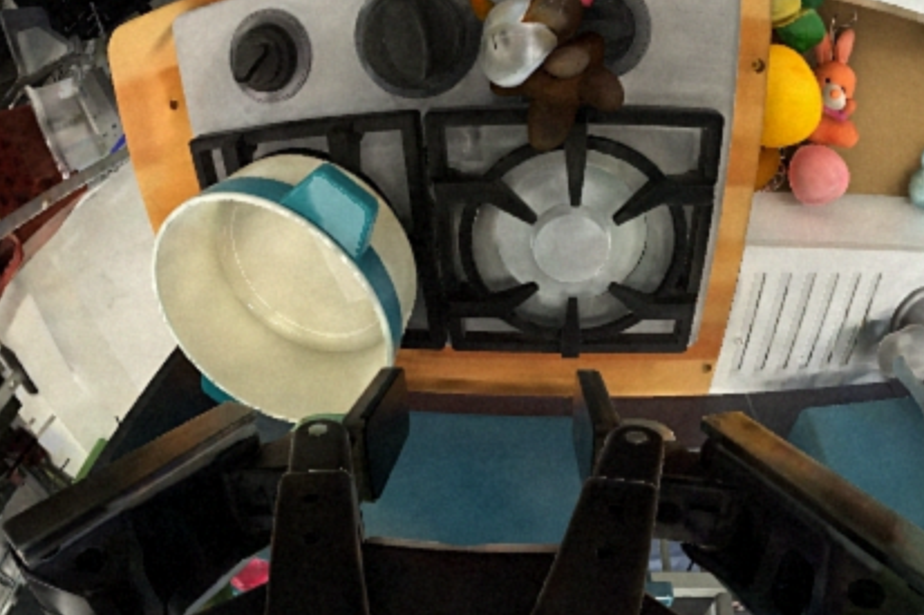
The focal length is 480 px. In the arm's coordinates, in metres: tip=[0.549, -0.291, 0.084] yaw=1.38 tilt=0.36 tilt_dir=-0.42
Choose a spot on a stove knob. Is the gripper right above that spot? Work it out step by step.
Stove knob: pixel (432, 34)
Where the gripper would land: (519, 218)
Offset right in the image: about -0.036 m
Offset up in the image: about 0.092 m
Image right, in the arm's axes = (cos(yaw), sin(yaw)) = (cos(1.38), sin(1.38)) = (0.190, 0.982)
Image up, in the arm's axes = (-sin(yaw), cos(yaw)) = (-0.982, 0.190)
Move = offset right * image right + offset up * image up = -0.036 * (0.190, 0.982) + 0.092 * (-0.982, 0.190) = (-0.097, -0.018) m
New position = tip + move = (0.549, -0.291) + (-0.097, -0.018) = (0.452, -0.309) m
Length of the move = sqrt((-0.097)^2 + (-0.018)^2) = 0.099 m
Lined up (within 0.02 m)? 0.099 >= 0.02, so no
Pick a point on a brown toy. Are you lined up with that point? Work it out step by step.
Brown toy: pixel (531, 27)
Where the gripper would land: (519, 218)
Offset right in the image: about 0.007 m
Offset up in the image: about 0.095 m
Image right, in the arm's axes = (cos(yaw), sin(yaw)) = (cos(1.38), sin(1.38)) = (0.190, 0.982)
Image up, in the arm's axes = (-sin(yaw), cos(yaw)) = (-0.982, 0.190)
Move = offset right * image right + offset up * image up = 0.007 * (0.190, 0.982) + 0.095 * (-0.982, 0.190) = (-0.092, 0.025) m
New position = tip + move = (0.549, -0.291) + (-0.092, 0.025) = (0.457, -0.266) m
Length of the move = sqrt((-0.092)^2 + 0.025^2) = 0.095 m
Lined up (within 0.02 m)? 0.095 >= 0.02, so no
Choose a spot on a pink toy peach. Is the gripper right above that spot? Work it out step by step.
Pink toy peach: pixel (819, 177)
Where the gripper would land: (519, 218)
Offset right in the image: about 0.200 m
Offset up in the image: about 0.013 m
Image right, in the arm's axes = (cos(yaw), sin(yaw)) = (cos(1.38), sin(1.38)) = (0.190, 0.982)
Image up, in the arm's axes = (-sin(yaw), cos(yaw)) = (-0.982, 0.190)
Move = offset right * image right + offset up * image up = 0.200 * (0.190, 0.982) + 0.013 * (-0.982, 0.190) = (0.025, 0.199) m
New position = tip + move = (0.549, -0.291) + (0.025, 0.199) = (0.574, -0.092) m
Length of the move = sqrt(0.025^2 + 0.199^2) = 0.201 m
Lined up (within 0.02 m)? 0.201 >= 0.02, so no
